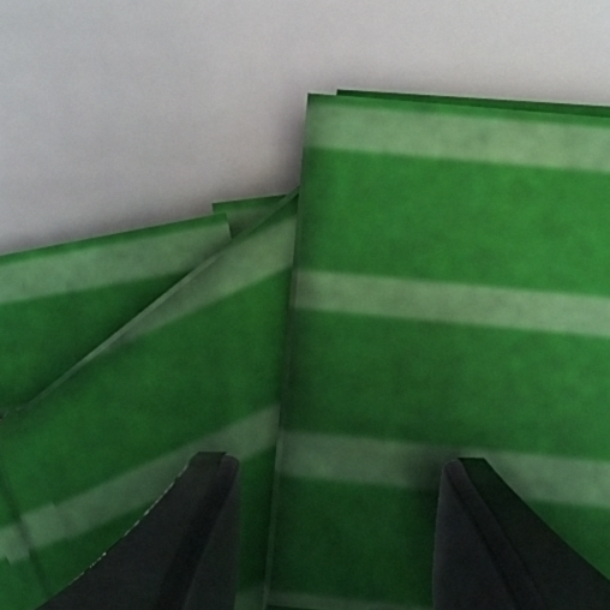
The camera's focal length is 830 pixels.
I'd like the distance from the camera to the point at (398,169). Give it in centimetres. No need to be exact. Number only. 13
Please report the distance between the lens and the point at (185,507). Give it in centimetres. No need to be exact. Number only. 10
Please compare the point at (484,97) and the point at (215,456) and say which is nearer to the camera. point at (215,456)
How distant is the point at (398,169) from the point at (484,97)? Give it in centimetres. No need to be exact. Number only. 3
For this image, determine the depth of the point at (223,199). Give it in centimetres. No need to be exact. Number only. 16
